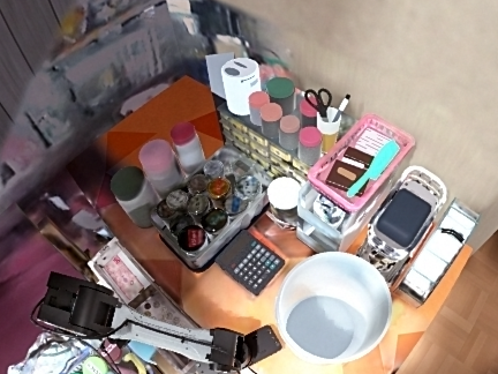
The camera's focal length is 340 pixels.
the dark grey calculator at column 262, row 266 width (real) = 143 millimeters
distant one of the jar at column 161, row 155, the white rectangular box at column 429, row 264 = the jar
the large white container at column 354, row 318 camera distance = 739 millimeters
